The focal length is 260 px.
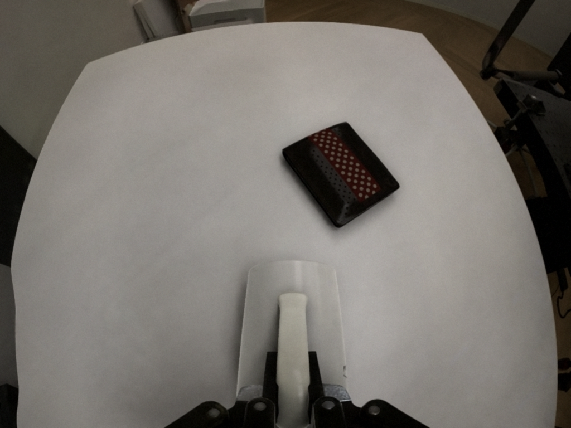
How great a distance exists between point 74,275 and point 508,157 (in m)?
1.991

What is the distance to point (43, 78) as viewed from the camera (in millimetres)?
481

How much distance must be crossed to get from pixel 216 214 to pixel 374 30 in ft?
1.647

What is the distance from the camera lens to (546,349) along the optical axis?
19.6cm

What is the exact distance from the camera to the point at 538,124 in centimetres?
29.9

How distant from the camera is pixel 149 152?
12.02 inches

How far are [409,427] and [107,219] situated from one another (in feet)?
1.109

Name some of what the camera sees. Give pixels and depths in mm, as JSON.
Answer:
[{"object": "dark wallet", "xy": [349, 187], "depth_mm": 260}]

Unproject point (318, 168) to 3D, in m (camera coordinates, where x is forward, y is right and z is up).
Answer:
(0.267, 0.034, 0.048)

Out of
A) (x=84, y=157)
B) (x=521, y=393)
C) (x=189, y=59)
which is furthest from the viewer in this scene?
(x=189, y=59)

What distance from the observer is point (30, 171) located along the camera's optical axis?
48.7 centimetres

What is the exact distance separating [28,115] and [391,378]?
0.984 meters

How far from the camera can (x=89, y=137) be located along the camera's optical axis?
321 millimetres

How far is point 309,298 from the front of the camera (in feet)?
0.537

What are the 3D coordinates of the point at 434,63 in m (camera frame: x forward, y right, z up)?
(0.404, 0.296, 0.299)

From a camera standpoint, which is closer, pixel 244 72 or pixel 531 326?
pixel 531 326

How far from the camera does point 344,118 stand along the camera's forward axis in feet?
1.075

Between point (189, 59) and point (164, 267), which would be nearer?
point (164, 267)
